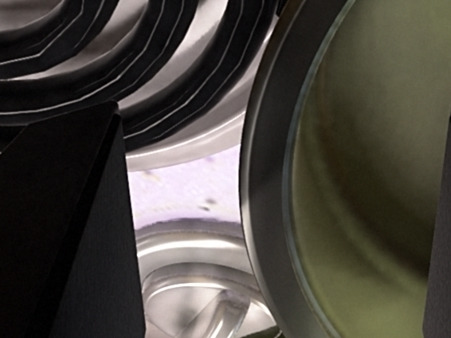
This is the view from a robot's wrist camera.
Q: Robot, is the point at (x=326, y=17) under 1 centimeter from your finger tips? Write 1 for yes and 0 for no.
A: 0
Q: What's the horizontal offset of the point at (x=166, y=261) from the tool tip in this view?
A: Best guess: 2.5 centimeters left.
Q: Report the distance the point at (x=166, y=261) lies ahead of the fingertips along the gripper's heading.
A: The point at (x=166, y=261) is 7.7 centimeters ahead.
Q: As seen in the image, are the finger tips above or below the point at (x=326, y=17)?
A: The finger tips appear below the point at (x=326, y=17) in the image.
